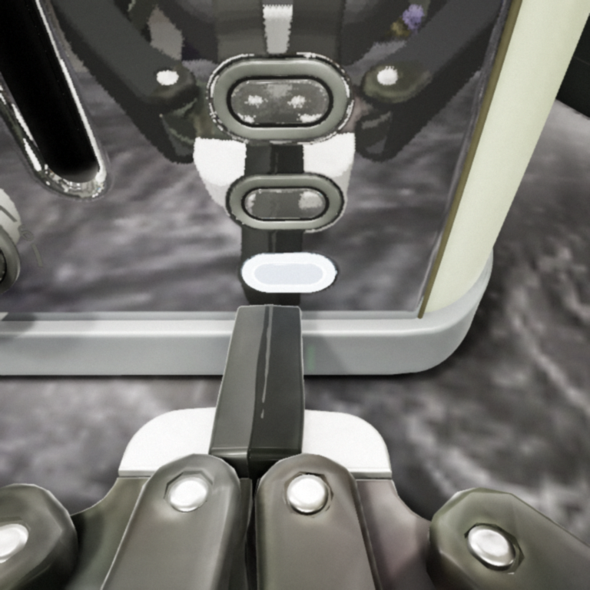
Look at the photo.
Is pixel [248, 234] or is pixel [94, 446] the farther one from the camera? Answer in a sentence.

I think pixel [94, 446].

Of pixel [353, 116] and pixel [528, 442], is the latter farther from the camera? True or false?

true

What distance is there between pixel [15, 431] and pixel [248, 234]? Tell me briefly.

Roughly 0.082 m.

distance camera pixel [103, 406]
Tell me briefly.

Approximately 0.122 m.

Tell me the distance from the viewpoint to pixel [15, 431]. Tell me briefly.

About 0.119 m.

Say how far pixel [528, 442] is from pixel [94, 446]. Tell me briefly.

roughly 0.102 m

Range to pixel [576, 455]? Tell me briefly.

0.112 m.

how far between pixel [103, 406] and pixel [353, 116]
Tell me briefly.

Looks like 0.095 m.

